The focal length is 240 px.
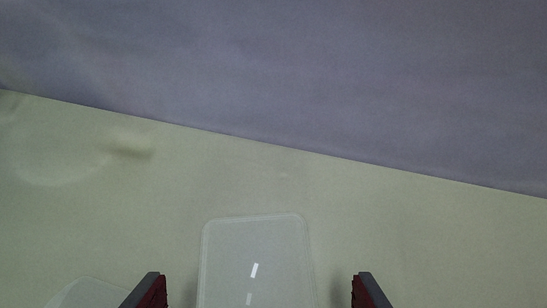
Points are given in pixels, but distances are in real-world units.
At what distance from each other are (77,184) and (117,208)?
0.132 ft

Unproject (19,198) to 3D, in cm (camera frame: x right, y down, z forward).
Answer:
(-18.7, 3.3, 17.7)

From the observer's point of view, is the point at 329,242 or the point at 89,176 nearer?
the point at 329,242

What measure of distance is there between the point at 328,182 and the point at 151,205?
0.431 feet

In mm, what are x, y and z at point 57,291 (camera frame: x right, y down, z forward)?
(-132, 84, 147)

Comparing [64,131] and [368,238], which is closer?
[368,238]

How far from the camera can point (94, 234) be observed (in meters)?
0.164

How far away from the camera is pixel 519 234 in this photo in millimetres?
164

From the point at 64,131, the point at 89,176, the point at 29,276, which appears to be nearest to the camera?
the point at 29,276

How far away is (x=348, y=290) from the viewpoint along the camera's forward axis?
147 millimetres

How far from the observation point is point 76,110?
0.220m

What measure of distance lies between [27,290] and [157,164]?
0.343ft

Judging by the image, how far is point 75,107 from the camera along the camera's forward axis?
0.222m

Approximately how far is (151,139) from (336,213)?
0.161m

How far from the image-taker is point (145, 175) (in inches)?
7.34

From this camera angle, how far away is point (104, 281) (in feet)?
0.490

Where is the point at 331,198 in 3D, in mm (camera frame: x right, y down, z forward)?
(43, 33, 177)

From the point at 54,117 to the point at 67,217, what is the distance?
10.4 centimetres

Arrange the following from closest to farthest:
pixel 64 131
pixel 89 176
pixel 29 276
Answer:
1. pixel 29 276
2. pixel 89 176
3. pixel 64 131

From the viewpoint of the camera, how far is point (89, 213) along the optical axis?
171mm

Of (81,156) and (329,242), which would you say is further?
(81,156)

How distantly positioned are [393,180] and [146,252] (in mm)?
184

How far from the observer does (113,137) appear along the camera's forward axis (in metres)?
0.204
